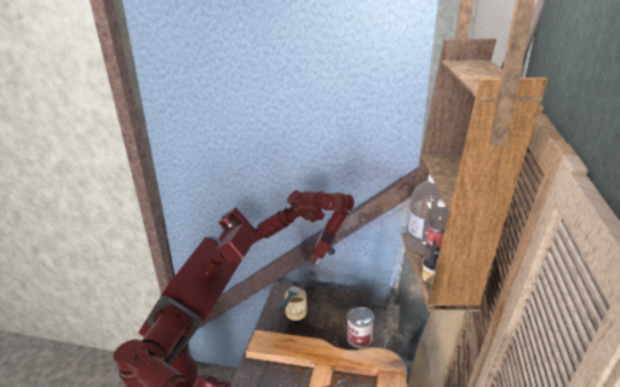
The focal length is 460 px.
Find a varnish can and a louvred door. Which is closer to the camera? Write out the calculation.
Varnish can: at (361, 340), depth ≈ 188.2 cm
Louvred door: at (592, 243), depth ≈ 89.2 cm
Compare the depths: 89.2 < 188.2
Closer: louvred door
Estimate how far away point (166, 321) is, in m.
1.449
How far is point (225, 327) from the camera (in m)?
2.608
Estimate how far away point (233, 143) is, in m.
2.031
